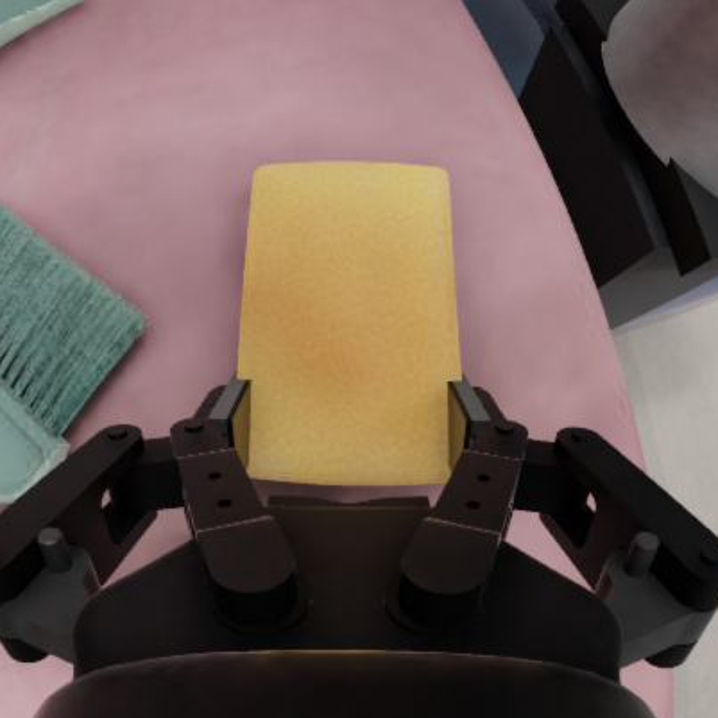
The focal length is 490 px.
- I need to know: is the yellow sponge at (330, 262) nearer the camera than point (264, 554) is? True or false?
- false
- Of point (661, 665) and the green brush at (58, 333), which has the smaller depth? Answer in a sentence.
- Of the green brush at (58, 333) and point (661, 665), the one nearer the lens is point (661, 665).
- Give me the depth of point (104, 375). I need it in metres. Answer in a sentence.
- In camera coordinates, point (104, 375) has a depth of 0.17 metres.
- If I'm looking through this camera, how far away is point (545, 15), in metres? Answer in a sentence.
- Point (545, 15) lies at roughly 0.38 metres from the camera.
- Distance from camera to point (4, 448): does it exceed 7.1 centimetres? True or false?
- true
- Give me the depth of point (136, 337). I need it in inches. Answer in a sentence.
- The depth of point (136, 337) is 7 inches.
